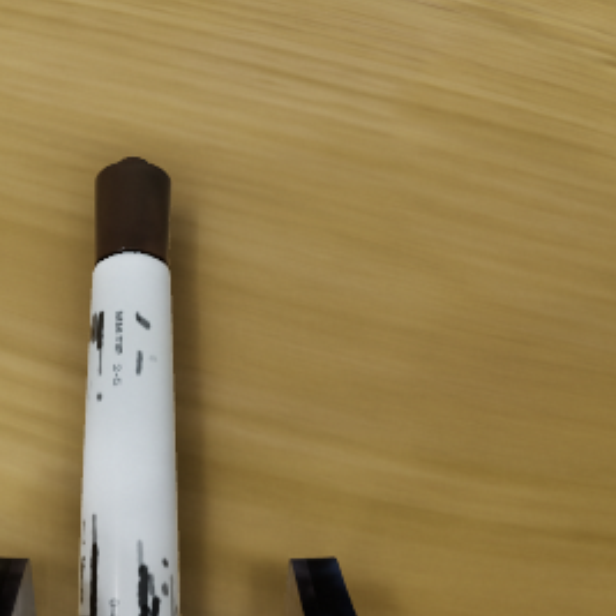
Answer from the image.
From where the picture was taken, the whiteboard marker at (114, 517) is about 12.2 centimeters away.
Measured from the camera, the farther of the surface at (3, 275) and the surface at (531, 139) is the surface at (531, 139).
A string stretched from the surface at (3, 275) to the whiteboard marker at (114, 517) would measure 6.7 centimeters.
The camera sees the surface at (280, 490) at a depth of 14.8 centimeters.
